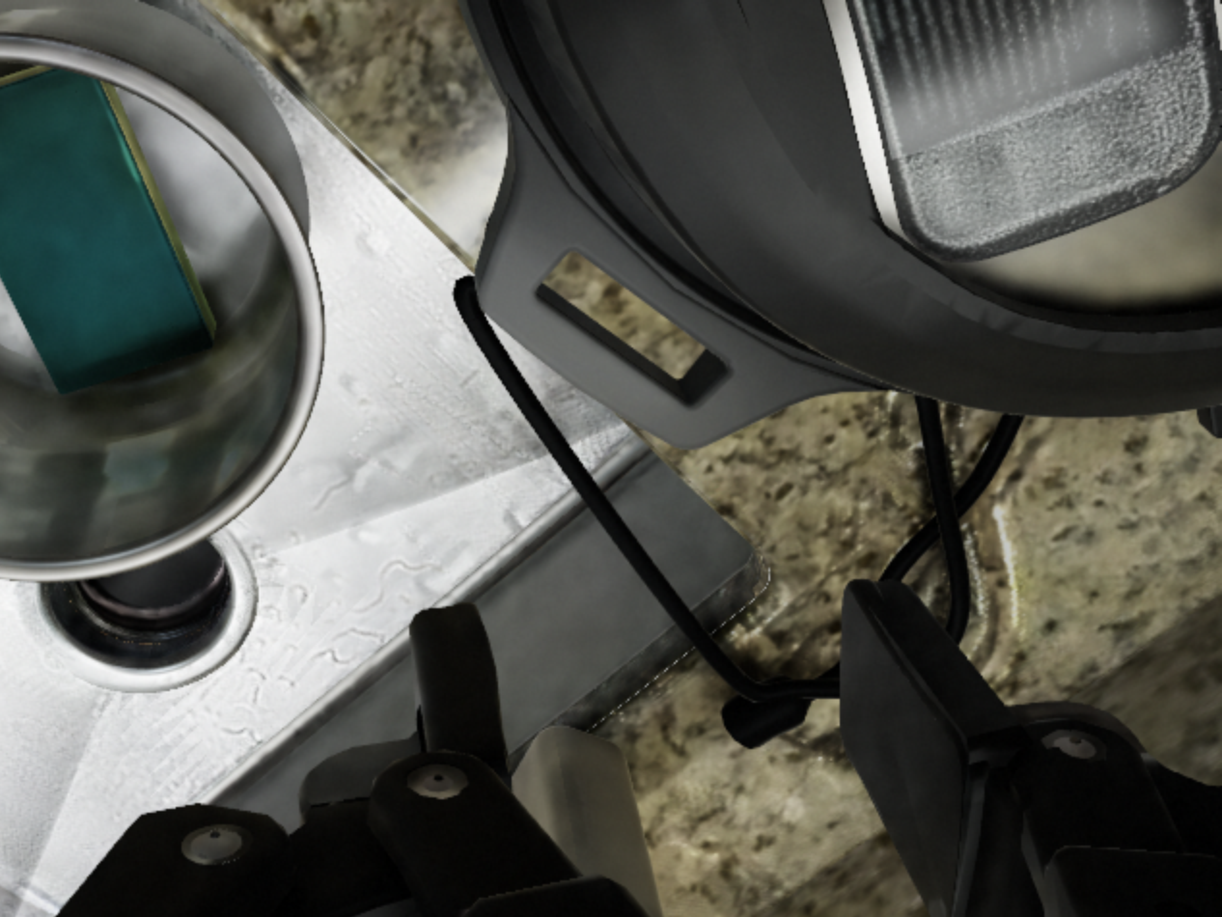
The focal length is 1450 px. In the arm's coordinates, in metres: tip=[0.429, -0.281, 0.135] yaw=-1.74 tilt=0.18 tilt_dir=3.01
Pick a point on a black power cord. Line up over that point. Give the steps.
Black power cord: at (746, 721)
Going straight down, the gripper lands at: (529, 291)
Gap right in the picture ~ 0.103 m
Gap up in the picture ~ -0.246 m
Picture right, in the arm's axes = (cos(yaw), sin(yaw)) = (cos(-1.74), sin(-1.74)) = (-0.168, -0.986)
Picture up, in the arm's axes = (-sin(yaw), cos(yaw)) = (0.986, -0.168)
Move = gap right * picture right + gap up * picture up = 0.103 * (-0.168, -0.986) + (-0.246) * (0.986, -0.168) = (-0.260, -0.060) m
Target = tip + move = (0.429, -0.281) + (-0.260, -0.060) = (0.169, -0.341) m
Length of the move = sqrt((-0.260)**2 + (-0.060)**2) = 0.267 m
Lined up before moving (within 0.02 m)? 0.267 >= 0.02, so no
